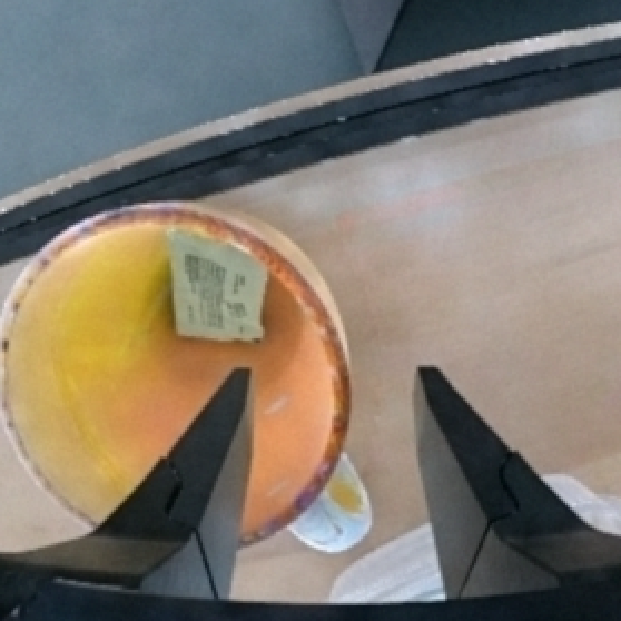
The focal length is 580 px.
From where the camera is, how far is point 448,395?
11.6 centimetres

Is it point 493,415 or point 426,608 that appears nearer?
point 426,608

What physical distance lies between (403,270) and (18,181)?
1057 millimetres

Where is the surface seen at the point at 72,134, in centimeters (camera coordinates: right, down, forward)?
(-46.4, -33.5, 102.6)

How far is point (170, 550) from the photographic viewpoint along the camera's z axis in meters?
0.07

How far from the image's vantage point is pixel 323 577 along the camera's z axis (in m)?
0.25

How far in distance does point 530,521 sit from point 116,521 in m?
0.07

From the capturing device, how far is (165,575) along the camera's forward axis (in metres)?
0.07

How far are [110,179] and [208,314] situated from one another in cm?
6.1

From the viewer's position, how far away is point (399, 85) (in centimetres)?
19.1

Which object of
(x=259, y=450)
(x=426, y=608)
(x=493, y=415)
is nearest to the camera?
(x=426, y=608)

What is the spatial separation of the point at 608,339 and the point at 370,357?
105 millimetres

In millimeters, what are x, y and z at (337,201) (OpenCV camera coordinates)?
(10, -42, 219)

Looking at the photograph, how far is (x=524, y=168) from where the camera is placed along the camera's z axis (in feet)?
0.71

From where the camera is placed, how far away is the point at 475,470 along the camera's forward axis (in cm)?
9.5

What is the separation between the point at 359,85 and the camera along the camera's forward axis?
21.0 centimetres

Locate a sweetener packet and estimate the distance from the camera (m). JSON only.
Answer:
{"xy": [205, 279], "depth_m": 0.188}
